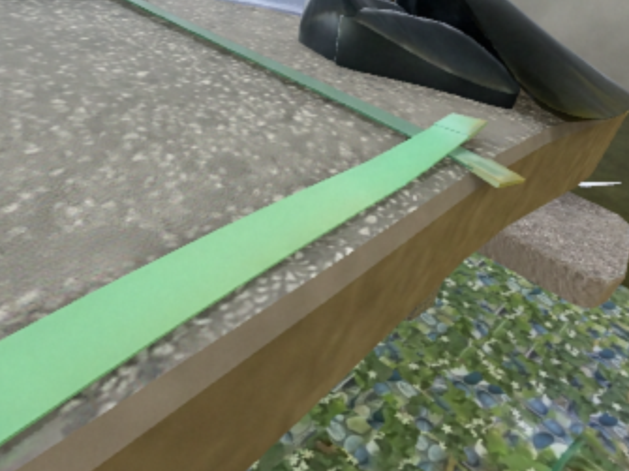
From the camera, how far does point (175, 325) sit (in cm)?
8.4

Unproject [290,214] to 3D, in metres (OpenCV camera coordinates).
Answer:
(-0.006, -0.004, 0.119)

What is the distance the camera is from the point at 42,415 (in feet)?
0.22

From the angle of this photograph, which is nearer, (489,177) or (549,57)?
(489,177)

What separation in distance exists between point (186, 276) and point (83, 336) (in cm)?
2.3

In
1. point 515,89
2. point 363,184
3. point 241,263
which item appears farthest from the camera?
point 515,89

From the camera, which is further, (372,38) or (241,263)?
(372,38)

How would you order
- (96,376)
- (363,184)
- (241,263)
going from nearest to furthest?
(96,376) → (241,263) → (363,184)

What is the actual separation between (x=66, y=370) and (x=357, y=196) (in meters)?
0.09

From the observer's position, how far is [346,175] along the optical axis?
142mm

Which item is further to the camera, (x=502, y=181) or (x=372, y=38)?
(x=372, y=38)

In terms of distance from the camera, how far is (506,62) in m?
0.24

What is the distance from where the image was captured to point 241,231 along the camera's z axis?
10.9cm

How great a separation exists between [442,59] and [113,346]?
22.8cm

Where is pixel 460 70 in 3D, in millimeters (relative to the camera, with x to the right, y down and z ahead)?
(80, -85, 243)

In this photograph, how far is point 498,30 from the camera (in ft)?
0.83

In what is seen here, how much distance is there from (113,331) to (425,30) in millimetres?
241

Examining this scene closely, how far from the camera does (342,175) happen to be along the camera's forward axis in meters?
0.14

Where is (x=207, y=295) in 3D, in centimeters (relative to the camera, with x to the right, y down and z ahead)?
(-2.2, 1.3, 9.1)

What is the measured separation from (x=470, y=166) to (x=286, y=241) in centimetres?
8.9

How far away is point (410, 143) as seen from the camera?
6.68 inches

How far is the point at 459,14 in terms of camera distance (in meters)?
0.28

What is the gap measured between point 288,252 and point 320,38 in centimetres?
19.3
